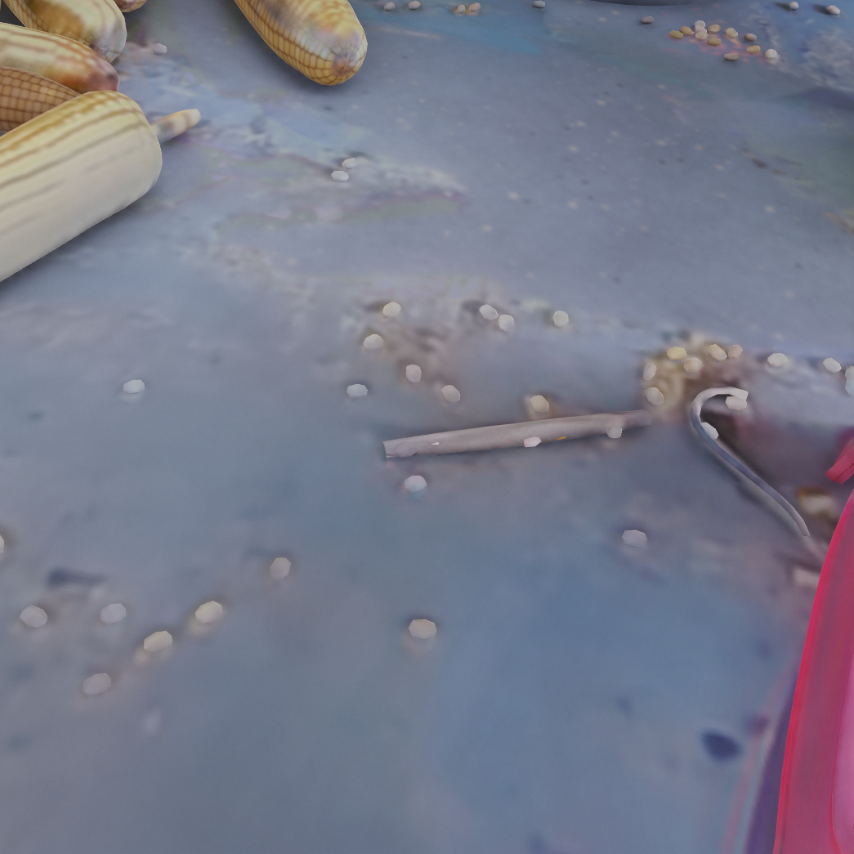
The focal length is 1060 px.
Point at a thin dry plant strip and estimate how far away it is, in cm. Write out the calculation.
Location: (462, 442)
Edge pixels: (385, 450), (651, 418)
Span in the image = √((651 − 385)² + (450 − 418)²) = 268 px
Actual span ≈ 11.6 cm
Distance = focal length × actual span / span in the image = 1060 × 11.6 / 268 = 45.9 cm
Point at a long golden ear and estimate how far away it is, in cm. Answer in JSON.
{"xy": [317, 33], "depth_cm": 58.1}
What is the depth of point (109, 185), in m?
0.485
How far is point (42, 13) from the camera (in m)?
0.579
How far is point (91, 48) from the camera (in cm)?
58.4
